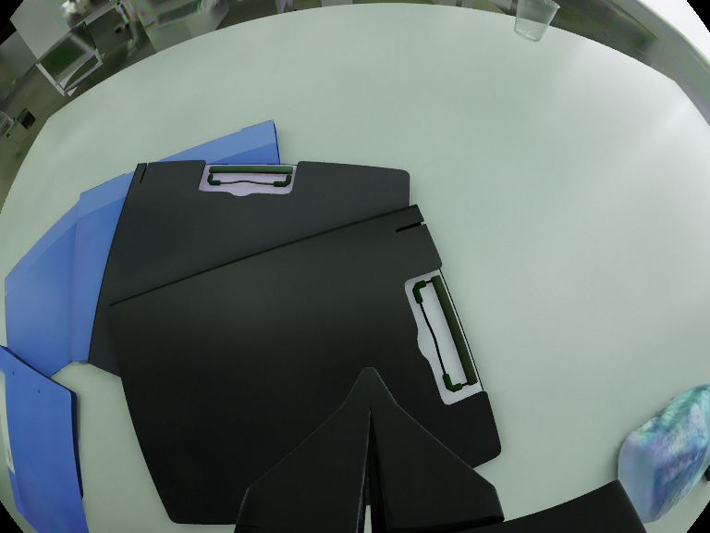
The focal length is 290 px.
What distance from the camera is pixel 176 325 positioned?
0.725 ft

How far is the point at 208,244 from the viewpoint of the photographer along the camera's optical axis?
0.25 metres

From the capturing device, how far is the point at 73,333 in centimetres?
23.2

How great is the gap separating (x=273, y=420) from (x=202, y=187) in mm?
239

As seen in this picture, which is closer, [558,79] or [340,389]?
[340,389]

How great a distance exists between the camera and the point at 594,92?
366 mm

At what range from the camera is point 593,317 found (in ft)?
0.75

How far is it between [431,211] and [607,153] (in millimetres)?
338

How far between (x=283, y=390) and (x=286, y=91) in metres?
0.38

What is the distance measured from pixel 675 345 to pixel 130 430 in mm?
649

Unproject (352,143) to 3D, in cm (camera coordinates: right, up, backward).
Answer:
(-0.3, 13.8, -31.1)

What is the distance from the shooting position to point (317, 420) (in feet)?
0.66

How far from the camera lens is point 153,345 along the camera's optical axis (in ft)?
0.71

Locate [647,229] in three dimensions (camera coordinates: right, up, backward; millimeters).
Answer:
(409, 51, -261)

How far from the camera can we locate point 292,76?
0.37 metres

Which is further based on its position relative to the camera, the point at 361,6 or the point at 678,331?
the point at 361,6

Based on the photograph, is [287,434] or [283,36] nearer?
[287,434]
